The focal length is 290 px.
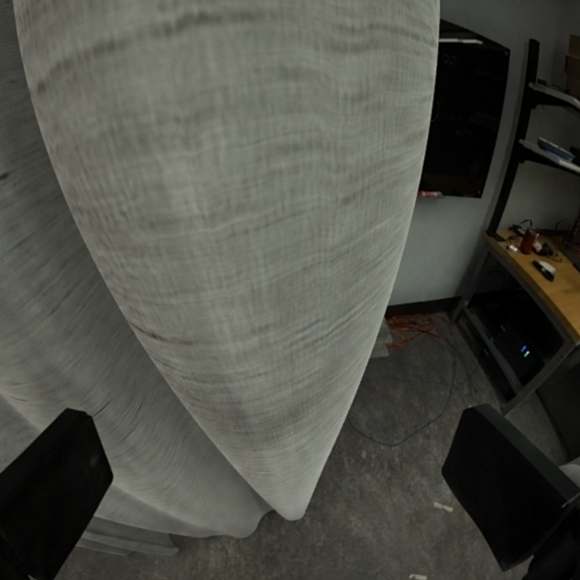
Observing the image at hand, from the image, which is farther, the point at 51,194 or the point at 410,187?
the point at 51,194

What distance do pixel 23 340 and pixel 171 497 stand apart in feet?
1.074

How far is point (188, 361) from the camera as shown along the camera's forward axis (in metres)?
0.064

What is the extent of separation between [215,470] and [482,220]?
1.901 m

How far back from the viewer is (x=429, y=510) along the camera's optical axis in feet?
3.536

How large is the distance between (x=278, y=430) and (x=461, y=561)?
171.6 cm

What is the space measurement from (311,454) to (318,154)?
160 mm

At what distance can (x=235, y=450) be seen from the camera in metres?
0.116

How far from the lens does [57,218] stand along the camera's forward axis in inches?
4.38

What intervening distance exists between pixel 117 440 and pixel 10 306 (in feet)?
0.482

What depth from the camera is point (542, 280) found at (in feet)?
3.977

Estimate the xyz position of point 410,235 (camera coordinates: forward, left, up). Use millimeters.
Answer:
(1560, -682, 310)

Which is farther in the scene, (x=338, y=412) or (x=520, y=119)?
(x=520, y=119)

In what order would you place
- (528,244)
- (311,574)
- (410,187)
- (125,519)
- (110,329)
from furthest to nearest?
1. (528,244)
2. (311,574)
3. (125,519)
4. (110,329)
5. (410,187)

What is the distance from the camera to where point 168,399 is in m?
0.257

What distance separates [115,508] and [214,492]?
22.2 cm

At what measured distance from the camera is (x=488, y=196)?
1.436m

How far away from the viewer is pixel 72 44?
0.020 meters

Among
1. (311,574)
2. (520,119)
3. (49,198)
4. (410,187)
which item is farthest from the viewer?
(520,119)

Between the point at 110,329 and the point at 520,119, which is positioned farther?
the point at 520,119

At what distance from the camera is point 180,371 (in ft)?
0.228

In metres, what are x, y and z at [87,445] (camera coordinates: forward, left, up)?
(0.047, 0.044, -0.034)

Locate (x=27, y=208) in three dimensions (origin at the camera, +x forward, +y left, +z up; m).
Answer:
(0.091, 0.116, 0.037)
